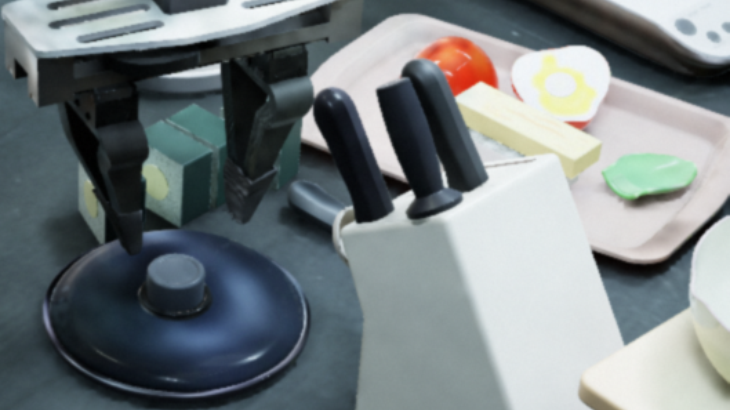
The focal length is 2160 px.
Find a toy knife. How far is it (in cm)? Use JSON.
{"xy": [329, 118], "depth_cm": 85.7}
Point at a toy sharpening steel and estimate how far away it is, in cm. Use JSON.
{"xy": [413, 129], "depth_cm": 83.5}
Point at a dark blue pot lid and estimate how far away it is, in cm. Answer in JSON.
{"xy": [185, 300], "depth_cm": 96.8}
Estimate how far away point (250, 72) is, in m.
0.933
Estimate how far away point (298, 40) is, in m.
0.917
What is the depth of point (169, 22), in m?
0.881
